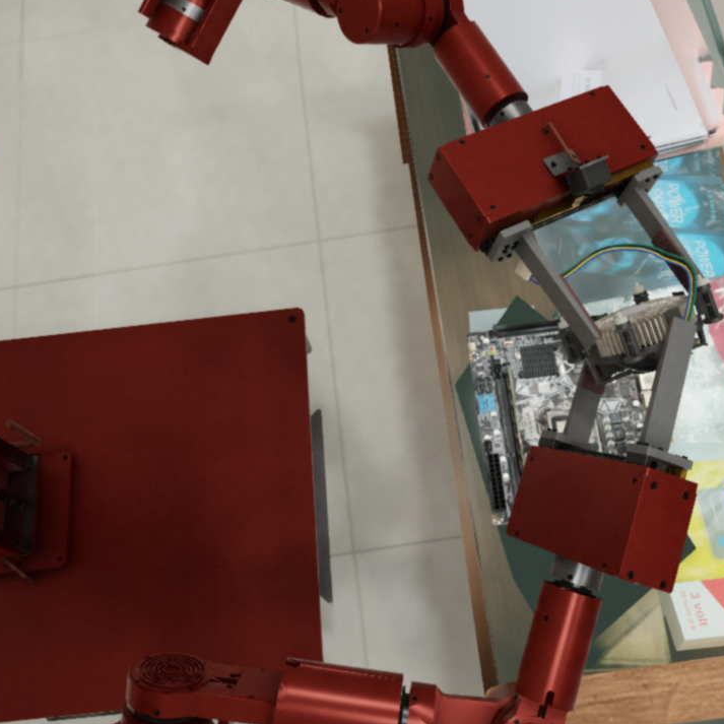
Which is closer to the camera if you compare point (652, 211) and point (690, 129)?

point (652, 211)

Tell me the distance from the viewpoint to point (124, 610). I need it in millimetres.

1404

Need depth of point (621, 452) from the camera. I need it in millimetres.

867

